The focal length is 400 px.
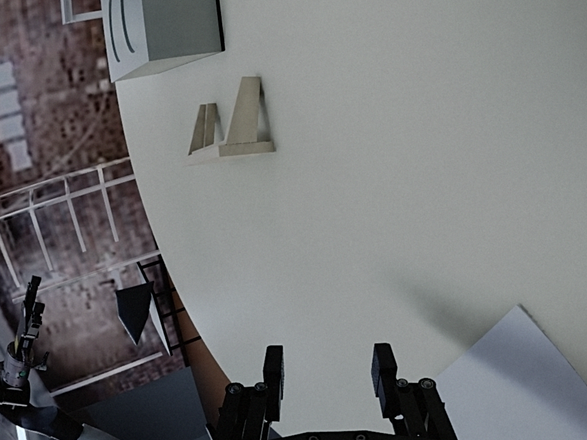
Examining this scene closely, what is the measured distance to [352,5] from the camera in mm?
183

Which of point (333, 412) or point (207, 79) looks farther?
point (207, 79)

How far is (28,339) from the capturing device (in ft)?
1.939

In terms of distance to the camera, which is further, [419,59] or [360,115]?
[360,115]

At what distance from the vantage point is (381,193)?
20.8 cm

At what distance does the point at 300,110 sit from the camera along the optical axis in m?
0.250

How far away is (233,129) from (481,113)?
0.174m

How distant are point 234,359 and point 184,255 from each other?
0.192 metres

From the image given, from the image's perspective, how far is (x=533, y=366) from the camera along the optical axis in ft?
0.480

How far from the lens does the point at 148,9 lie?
10.73 inches

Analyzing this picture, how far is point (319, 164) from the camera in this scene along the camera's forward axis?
24.9 cm

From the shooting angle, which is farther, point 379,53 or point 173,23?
point 173,23

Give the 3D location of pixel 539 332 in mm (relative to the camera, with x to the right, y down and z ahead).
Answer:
(101, 46, 141)

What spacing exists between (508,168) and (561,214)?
2.8 cm

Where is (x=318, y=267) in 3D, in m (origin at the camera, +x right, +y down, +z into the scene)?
(0.018, 0.034, 0.286)

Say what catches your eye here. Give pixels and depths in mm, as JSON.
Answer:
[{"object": "small wooden holder", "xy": [203, 133], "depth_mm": 362}]

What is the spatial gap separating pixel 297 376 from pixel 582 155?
0.336 metres

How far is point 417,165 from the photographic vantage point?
0.593 feet
